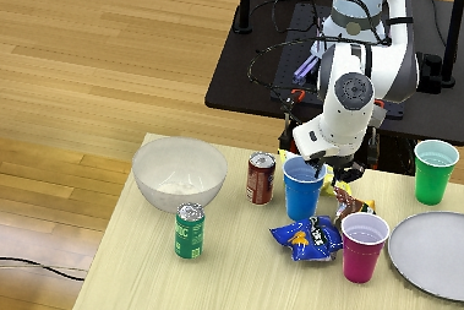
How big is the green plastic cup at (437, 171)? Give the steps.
Physical size ≈ 13.4 cm
Opposite edges: (437, 140), (437, 204)
Size in pixels = 204 - 140 = 64 px
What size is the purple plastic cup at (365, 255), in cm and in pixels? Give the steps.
Physical size ≈ 13.4 cm
Opposite edges: (365, 213), (365, 282)
Size in pixels = 282 - 213 = 69 px
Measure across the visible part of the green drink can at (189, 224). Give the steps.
Physical size ≈ 11.2 cm
Opposite edges: (187, 259), (191, 203)
Size in pixels = √((191 - 187)² + (259 - 203)²) = 56 px
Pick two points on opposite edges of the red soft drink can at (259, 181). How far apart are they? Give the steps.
Physical size ≈ 11.4 cm
Opposite edges: (257, 205), (263, 152)
Size in pixels = √((263 - 257)² + (205 - 152)²) = 53 px
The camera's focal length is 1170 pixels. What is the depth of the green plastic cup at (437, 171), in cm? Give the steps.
Depth = focal length × physical size / size in pixels = 1170 × 13.4 / 64 = 245.0 cm
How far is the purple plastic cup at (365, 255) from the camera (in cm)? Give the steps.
Depth = focal length × physical size / size in pixels = 1170 × 13.4 / 69 = 227.2 cm
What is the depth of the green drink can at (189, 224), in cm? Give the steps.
Depth = focal length × physical size / size in pixels = 1170 × 11.2 / 56 = 234.0 cm
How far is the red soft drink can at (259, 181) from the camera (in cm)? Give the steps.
Depth = focal length × physical size / size in pixels = 1170 × 11.4 / 53 = 251.7 cm
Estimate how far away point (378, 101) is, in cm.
265.5
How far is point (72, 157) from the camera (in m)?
3.769
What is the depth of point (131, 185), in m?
2.496
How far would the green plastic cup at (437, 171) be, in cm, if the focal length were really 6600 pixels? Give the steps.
Depth = focal length × physical size / size in pixels = 6600 × 13.4 / 64 = 1381.9 cm
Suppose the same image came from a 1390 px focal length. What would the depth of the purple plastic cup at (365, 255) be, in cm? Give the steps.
Depth = focal length × physical size / size in pixels = 1390 × 13.4 / 69 = 269.9 cm
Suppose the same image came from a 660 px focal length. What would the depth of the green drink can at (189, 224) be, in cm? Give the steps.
Depth = focal length × physical size / size in pixels = 660 × 11.2 / 56 = 132.0 cm
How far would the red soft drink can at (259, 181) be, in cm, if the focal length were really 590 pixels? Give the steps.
Depth = focal length × physical size / size in pixels = 590 × 11.4 / 53 = 126.9 cm
